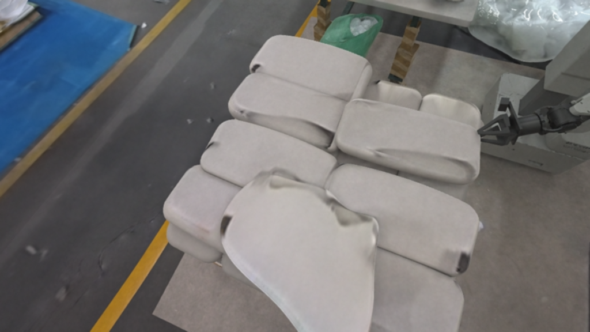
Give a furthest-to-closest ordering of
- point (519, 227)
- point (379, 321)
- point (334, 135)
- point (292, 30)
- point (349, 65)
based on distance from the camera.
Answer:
point (292, 30)
point (519, 227)
point (349, 65)
point (334, 135)
point (379, 321)

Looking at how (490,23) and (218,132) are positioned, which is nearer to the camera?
(218,132)

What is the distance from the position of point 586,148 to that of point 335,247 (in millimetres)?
1569

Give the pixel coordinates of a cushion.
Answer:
(442,161)

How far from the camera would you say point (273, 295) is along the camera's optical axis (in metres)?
0.73

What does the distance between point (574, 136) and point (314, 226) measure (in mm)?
1551

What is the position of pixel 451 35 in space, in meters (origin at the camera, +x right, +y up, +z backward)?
(1.269, 1.058, -2.319)

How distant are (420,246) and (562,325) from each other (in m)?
1.31

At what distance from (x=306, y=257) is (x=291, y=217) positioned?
4.68 inches

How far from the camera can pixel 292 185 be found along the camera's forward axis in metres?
0.87

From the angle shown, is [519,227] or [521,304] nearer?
[521,304]

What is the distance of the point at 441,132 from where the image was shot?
35.19 inches

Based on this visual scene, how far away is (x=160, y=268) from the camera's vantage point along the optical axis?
1.70m

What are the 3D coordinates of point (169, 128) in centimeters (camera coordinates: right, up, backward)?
(-94.2, 27.8, -213.8)

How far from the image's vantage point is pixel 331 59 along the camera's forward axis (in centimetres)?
108.0

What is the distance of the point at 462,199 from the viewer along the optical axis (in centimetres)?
91.8

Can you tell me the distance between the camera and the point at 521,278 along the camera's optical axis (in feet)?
5.03

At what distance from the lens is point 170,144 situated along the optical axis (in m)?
2.08
